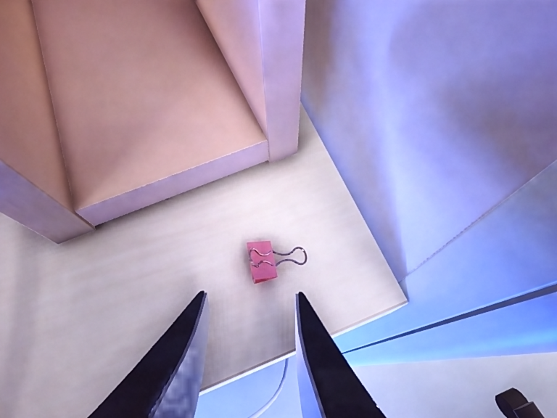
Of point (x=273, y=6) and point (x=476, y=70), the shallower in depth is point (x=476, y=70).
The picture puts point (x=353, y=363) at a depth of 0.280 m.
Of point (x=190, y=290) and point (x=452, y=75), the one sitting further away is point (x=190, y=290).
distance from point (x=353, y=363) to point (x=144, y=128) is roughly 0.239 m
